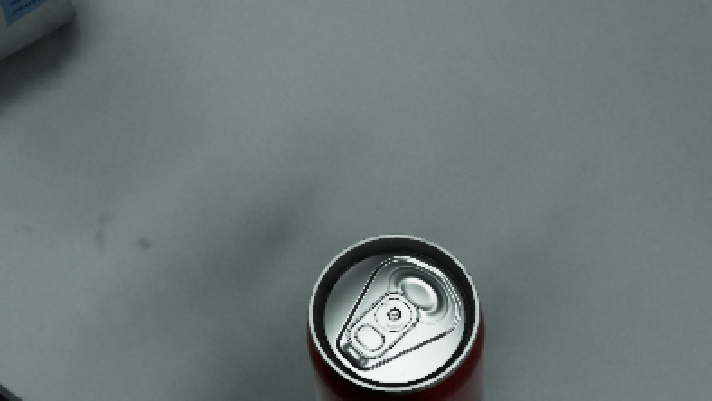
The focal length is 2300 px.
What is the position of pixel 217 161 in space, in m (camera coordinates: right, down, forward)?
(-0.055, -0.015, 0.909)

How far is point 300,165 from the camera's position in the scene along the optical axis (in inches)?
35.67

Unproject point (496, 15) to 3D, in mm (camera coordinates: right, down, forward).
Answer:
(57, -75, 932)

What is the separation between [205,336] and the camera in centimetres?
87.6

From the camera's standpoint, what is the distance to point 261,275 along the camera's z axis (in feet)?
2.907

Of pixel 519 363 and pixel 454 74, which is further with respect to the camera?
pixel 454 74

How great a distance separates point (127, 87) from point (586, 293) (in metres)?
0.203

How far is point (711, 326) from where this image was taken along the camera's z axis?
867 mm

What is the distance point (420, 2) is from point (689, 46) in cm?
11.0

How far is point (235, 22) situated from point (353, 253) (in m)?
0.232

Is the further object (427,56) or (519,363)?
(427,56)

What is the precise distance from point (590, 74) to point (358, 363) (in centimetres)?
24.5

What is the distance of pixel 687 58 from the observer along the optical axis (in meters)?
0.918

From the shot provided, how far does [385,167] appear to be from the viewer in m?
0.904

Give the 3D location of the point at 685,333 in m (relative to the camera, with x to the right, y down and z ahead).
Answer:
(0.124, 0.050, 0.866)

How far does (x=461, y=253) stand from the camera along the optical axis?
2.906ft

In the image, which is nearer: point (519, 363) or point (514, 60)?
point (519, 363)

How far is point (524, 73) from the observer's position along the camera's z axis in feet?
3.016

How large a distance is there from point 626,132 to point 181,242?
180 mm

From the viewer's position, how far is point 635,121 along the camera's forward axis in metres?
0.907

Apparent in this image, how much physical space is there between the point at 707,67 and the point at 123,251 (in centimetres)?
24.3
